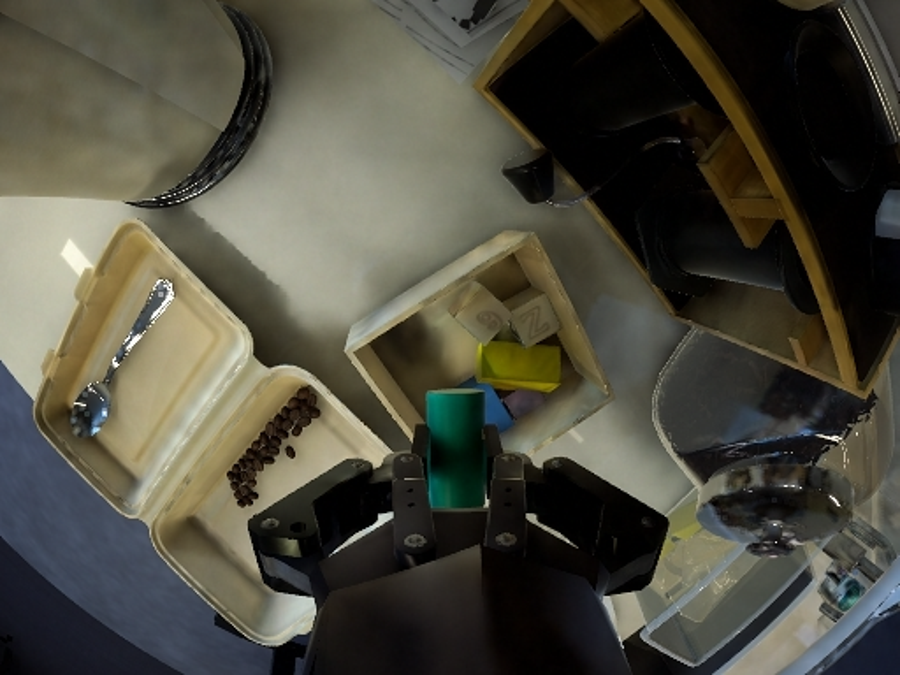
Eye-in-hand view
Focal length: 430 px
In this picture, the yellow block at <526, 373> is left of the gripper or right?
I'm going with right.
Do you need to move left to be aligned with the takeout clamshell container at <180, 366>?
yep
In this picture, how far from the camera is the takeout clamshell container at <180, 366>?
Somewhere near 28.1 centimetres.
if the hand moves 14 centimetres straight ahead, does it still fall short of the yellow block at <526, 373>
nope
